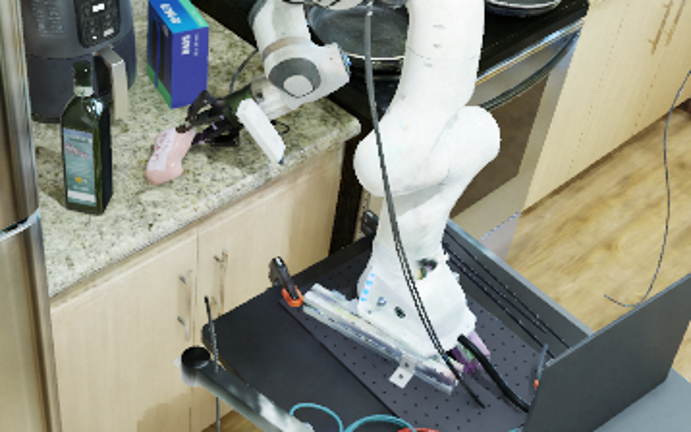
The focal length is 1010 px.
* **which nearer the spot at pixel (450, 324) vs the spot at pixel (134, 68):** the spot at pixel (450, 324)
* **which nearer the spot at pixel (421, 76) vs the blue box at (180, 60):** the spot at pixel (421, 76)
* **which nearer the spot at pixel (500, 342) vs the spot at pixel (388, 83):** the spot at pixel (500, 342)
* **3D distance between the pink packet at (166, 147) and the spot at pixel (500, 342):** 0.72m
